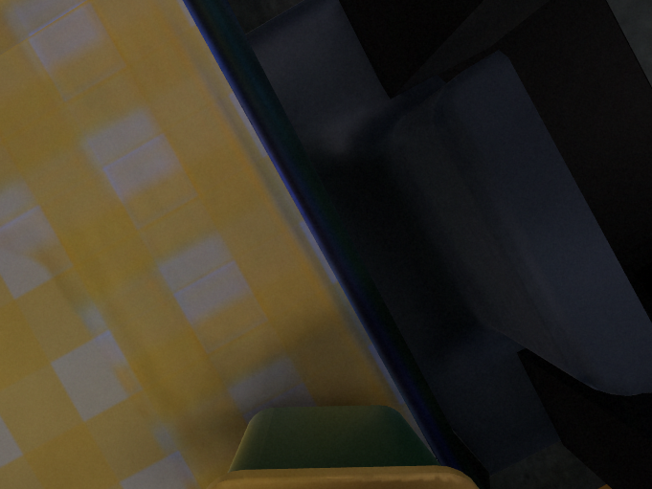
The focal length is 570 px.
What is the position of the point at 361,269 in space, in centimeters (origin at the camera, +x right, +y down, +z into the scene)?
(1.3, 0.9, 21.8)

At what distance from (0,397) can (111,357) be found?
0.153 ft

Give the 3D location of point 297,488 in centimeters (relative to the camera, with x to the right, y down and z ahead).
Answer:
(-0.7, 5.9, 13.7)

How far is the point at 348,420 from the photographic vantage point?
18.6cm

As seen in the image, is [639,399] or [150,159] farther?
[639,399]

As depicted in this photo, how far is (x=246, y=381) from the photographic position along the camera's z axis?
0.718ft

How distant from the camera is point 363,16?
0.640m

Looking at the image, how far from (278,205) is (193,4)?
8.0 cm

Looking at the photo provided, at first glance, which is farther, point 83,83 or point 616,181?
point 616,181

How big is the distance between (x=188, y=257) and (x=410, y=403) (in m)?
0.102

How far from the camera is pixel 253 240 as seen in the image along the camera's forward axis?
21.4 cm

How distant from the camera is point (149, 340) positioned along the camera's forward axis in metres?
0.216

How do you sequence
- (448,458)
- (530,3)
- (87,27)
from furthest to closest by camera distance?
(530,3) > (448,458) > (87,27)

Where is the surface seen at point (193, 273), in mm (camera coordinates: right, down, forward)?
(-51, 11, 214)

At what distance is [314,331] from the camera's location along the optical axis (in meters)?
0.218

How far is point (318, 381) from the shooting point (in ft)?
0.722

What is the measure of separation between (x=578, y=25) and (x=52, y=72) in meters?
0.871

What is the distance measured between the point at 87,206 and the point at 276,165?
0.239 ft

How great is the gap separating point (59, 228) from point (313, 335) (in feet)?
0.343

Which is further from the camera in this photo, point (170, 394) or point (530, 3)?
point (530, 3)

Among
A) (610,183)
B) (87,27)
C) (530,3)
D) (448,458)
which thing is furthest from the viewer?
(610,183)

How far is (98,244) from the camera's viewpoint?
0.212 meters

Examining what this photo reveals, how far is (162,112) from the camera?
0.685 ft
